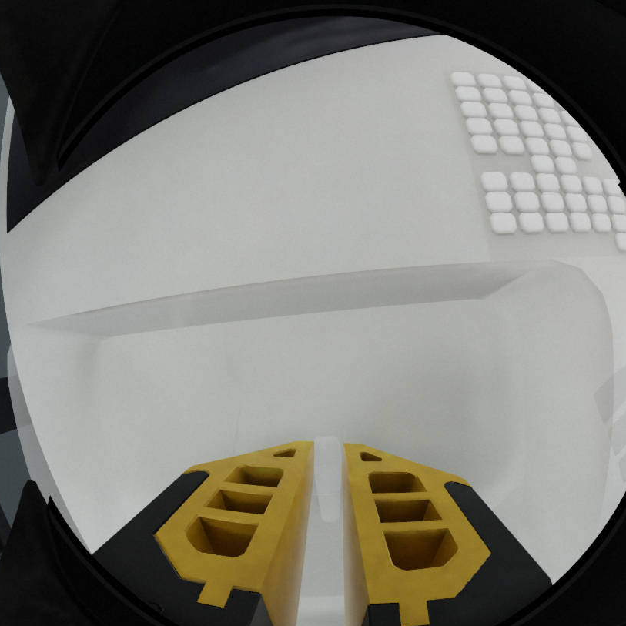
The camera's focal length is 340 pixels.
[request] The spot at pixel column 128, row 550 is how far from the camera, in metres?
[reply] 0.036 m
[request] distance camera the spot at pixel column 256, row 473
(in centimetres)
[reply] 7.3 cm
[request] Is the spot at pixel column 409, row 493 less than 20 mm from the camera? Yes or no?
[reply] No
